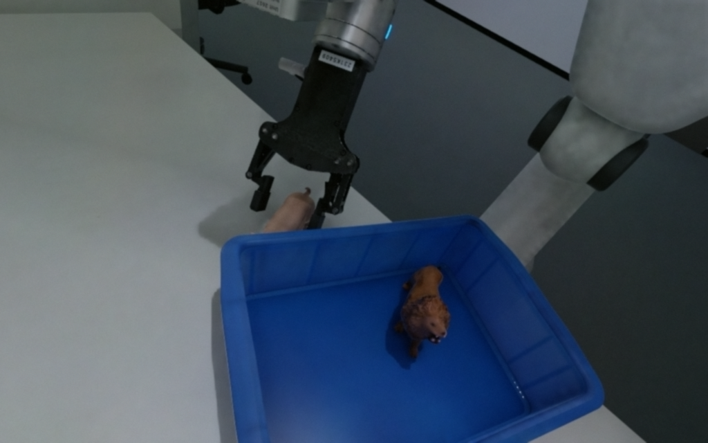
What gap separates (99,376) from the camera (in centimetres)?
23.7

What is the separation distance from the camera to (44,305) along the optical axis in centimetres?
25.7

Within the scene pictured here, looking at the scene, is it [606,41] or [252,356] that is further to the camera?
[606,41]

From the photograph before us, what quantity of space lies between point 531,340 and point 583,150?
0.406m

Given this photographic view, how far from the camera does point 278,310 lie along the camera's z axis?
299 millimetres

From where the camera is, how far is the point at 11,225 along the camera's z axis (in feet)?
0.955

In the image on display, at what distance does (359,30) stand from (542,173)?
0.750 metres

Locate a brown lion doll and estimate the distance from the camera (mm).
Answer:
(416,316), 262 mm

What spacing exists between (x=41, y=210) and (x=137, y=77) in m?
0.248

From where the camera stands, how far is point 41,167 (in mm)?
337

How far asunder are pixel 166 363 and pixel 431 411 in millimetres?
203

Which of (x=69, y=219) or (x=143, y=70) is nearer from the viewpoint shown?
(x=69, y=219)

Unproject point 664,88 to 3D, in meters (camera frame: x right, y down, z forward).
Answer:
(0.377, -0.162, 0.429)

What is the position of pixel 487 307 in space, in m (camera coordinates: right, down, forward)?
(0.127, 0.082, 0.337)

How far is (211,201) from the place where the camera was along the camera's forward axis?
1.195 feet

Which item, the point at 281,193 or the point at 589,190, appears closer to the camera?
the point at 281,193

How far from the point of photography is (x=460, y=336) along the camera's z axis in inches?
13.02

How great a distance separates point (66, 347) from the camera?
0.243 meters
